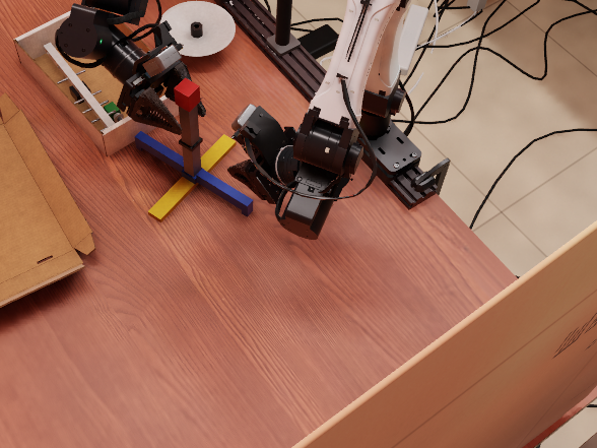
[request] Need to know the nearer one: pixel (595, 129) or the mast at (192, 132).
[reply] mast at (192, 132)
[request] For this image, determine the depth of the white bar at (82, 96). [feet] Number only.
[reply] 4.8
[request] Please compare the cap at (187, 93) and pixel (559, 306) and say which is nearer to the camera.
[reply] pixel (559, 306)
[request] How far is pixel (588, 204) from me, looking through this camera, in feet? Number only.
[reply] 7.7
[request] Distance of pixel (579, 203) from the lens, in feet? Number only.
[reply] 7.7
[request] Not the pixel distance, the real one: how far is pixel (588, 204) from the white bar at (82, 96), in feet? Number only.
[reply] 4.8
